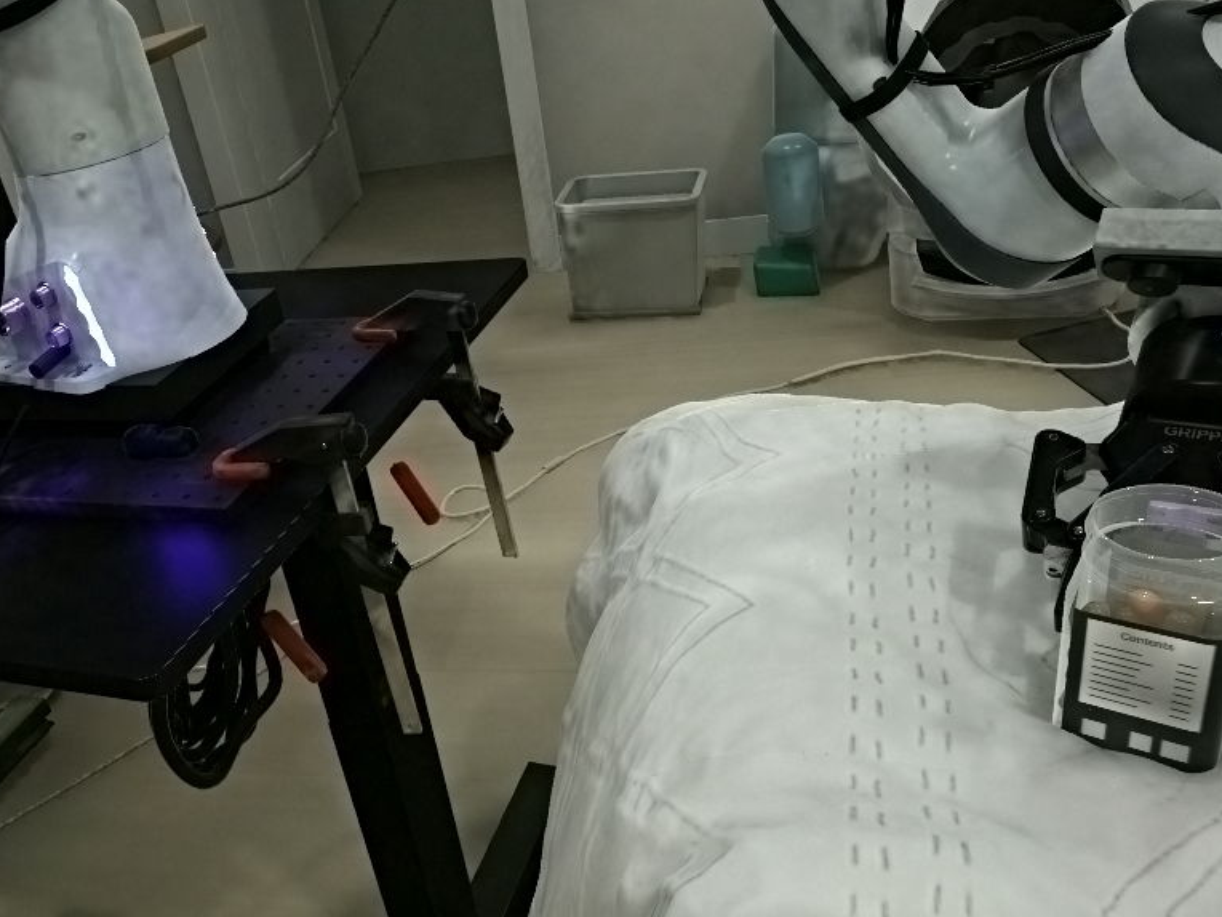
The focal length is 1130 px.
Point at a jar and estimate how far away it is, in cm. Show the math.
Position in the image: (1136, 605)
Edges: (1130, 753), (1185, 485)
Size in the image = sqrt((1185 - 1130)**2 + (753 - 485)**2) = 274 px
Physical size ~ 12.0 cm
Distance from the camera = focal length * physical size / size in the image = 1130 * 12.0 / 274 = 49.5 cm
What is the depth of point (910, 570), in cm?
62.6
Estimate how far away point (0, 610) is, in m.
0.677
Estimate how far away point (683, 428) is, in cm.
81.1
